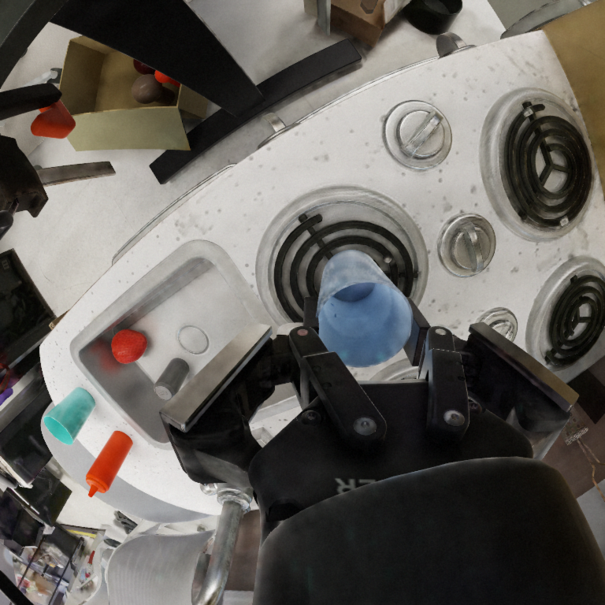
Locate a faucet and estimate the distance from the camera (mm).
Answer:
(202, 592), 168 mm

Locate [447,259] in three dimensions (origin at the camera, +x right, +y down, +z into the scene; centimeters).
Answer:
(11.4, -3.4, 21.8)

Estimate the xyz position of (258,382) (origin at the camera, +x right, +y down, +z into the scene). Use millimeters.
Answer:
(-16, 30, 111)

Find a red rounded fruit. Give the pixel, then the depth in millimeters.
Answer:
(133,347), 321 millimeters

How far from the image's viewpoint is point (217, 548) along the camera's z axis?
20.3cm

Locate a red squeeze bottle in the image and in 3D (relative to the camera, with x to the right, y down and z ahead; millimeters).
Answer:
[98,474], at (-243, 206, 266)

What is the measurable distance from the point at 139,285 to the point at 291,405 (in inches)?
7.25

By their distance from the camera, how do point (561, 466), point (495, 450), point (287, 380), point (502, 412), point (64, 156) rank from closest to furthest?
1. point (495, 450)
2. point (502, 412)
3. point (287, 380)
4. point (561, 466)
5. point (64, 156)

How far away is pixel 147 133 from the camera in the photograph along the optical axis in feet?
1.90

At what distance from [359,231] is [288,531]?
198mm

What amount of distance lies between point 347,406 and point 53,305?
1.29 m

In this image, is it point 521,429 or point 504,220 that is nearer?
point 521,429

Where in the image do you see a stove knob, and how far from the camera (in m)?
(412,127), 0.174 m

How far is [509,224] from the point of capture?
20.0cm

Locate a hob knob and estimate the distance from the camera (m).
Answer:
(476, 243), 0.197 m

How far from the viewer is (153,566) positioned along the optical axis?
50.9cm

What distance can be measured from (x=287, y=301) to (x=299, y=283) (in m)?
0.02

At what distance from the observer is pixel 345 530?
0.04 meters

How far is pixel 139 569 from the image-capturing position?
0.50 meters

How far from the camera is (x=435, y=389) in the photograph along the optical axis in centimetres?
8.2

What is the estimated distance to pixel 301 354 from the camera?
0.355ft

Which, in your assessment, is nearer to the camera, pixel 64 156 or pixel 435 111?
pixel 435 111

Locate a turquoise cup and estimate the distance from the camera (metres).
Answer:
(64, 421), 0.254 metres
